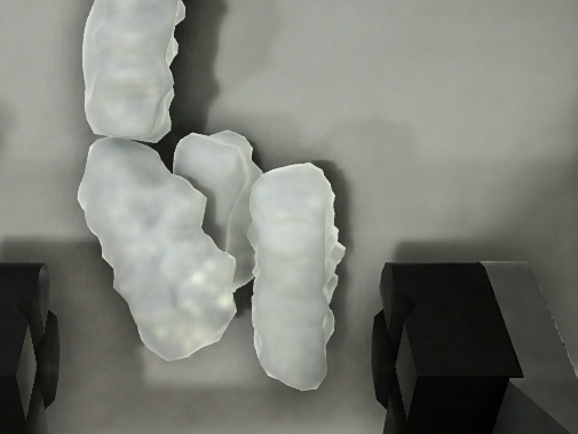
### Is pixel (575,199) less than 80 mm from the gripper's fingertips?
Options: Yes | No
Yes

